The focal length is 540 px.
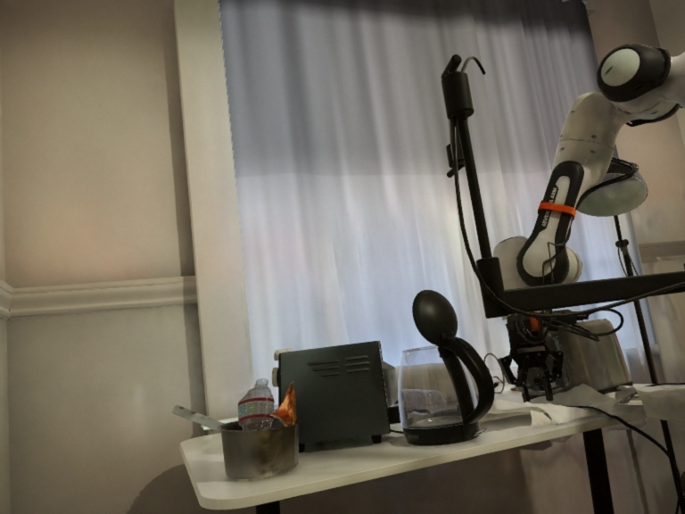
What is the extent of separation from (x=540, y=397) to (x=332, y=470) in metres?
0.588

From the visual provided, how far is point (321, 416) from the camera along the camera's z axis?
1087mm

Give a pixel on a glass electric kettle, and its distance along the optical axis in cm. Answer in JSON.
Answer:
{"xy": [429, 396], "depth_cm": 100.1}

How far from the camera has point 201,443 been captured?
139.3 centimetres

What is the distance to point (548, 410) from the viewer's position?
3.493 feet

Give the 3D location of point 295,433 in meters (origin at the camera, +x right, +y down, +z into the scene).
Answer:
(-0.084, 0.316, 0.962)

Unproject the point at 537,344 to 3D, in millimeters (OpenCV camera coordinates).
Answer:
(420, 190, 1158)

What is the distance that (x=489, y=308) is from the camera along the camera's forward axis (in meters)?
0.550

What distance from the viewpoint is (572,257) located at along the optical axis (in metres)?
1.084

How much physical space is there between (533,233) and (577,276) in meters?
0.153

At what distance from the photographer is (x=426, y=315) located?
40.55 inches

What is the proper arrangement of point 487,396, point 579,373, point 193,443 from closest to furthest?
point 487,396 → point 579,373 → point 193,443

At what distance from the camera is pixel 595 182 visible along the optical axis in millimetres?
1089

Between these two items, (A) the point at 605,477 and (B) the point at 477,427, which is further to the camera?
(A) the point at 605,477

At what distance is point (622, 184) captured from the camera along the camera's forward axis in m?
1.548

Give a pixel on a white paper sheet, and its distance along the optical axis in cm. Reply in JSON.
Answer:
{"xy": [657, 406], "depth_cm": 107.0}

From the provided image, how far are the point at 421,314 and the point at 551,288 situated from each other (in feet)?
1.522

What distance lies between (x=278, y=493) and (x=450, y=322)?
1.477ft

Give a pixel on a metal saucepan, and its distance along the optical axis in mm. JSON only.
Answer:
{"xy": [250, 449], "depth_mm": 910}
